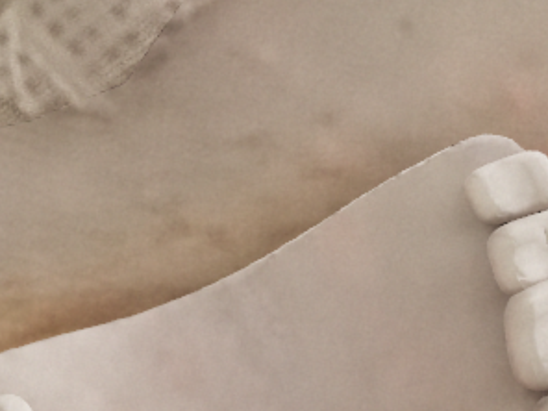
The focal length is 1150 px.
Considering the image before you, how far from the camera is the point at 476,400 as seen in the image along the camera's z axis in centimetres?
12.3

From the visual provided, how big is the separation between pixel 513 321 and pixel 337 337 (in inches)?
0.95

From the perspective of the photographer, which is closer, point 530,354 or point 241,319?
point 530,354

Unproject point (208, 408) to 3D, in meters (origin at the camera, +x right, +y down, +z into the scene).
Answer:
(-0.007, 0.023, 0.130)

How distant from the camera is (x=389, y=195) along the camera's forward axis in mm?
130

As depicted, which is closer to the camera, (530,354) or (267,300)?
(530,354)

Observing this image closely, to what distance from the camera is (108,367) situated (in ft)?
0.414

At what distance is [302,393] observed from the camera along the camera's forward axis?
0.432ft

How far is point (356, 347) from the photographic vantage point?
0.432 ft

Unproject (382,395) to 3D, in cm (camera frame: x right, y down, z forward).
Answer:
(1.2, 2.1, 13.0)

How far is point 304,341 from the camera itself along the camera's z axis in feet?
0.437

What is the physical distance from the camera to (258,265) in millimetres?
136

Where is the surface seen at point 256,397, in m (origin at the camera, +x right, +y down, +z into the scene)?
(-0.002, 0.022, 0.131)

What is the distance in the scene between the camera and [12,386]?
0.118 m

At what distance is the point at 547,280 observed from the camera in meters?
0.117

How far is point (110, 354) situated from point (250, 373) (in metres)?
0.016

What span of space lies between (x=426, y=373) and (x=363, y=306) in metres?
0.011

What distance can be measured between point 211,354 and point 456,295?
29 millimetres
